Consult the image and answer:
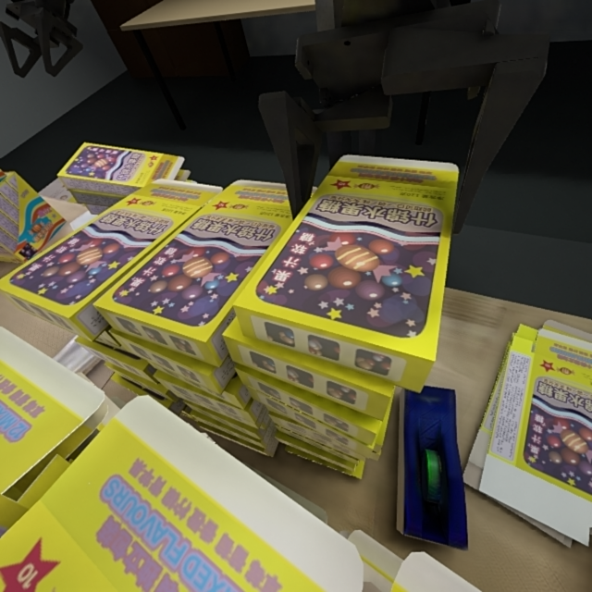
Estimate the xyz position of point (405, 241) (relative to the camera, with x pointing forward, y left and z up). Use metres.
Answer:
(0.179, -0.065, 0.032)

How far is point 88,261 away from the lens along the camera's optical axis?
9.88 inches

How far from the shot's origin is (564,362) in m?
0.392

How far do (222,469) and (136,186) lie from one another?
1.801 ft

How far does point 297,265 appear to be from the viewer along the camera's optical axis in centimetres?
17.2

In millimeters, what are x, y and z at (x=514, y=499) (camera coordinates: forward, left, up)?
(326, -236, -219)

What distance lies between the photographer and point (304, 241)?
187 mm

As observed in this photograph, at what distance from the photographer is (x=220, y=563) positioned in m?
0.083

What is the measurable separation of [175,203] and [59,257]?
111mm

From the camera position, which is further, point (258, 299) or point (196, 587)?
point (258, 299)

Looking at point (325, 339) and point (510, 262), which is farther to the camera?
point (510, 262)

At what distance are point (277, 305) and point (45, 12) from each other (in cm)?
70.8

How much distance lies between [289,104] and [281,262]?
9.7 centimetres

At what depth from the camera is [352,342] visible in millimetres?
137

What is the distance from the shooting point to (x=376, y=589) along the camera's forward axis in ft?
0.451

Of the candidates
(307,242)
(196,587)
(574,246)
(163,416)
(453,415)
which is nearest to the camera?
(196,587)

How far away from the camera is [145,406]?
0.371ft
